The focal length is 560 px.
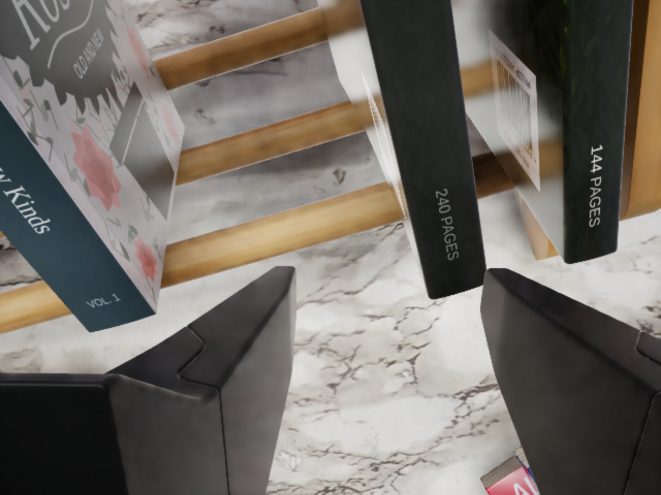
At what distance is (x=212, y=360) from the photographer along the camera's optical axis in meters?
0.07

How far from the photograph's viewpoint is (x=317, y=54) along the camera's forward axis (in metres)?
0.29

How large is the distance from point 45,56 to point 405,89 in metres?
0.10

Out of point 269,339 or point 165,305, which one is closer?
point 269,339

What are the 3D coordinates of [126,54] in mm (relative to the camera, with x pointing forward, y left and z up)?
(217, 79, 75)

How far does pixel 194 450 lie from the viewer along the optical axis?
54mm

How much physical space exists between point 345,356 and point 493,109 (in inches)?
5.94

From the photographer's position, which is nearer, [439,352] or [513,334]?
[513,334]

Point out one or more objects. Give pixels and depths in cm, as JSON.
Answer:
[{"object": "black book", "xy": [413, 104], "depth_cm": 11.0}, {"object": "wooden shelf", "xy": [242, 252], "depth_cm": 19.4}]

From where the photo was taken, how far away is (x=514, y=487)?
25.0 centimetres

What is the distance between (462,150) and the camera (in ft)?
0.39

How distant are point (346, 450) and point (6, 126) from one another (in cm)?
21.2

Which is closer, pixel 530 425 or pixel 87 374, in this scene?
pixel 87 374

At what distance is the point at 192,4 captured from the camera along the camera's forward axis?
0.991 feet

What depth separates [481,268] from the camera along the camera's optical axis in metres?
0.14

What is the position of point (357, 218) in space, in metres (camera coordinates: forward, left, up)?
(0.190, -0.009, 0.010)

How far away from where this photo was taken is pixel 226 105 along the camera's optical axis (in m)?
0.30

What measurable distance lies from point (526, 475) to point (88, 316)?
7.80 inches
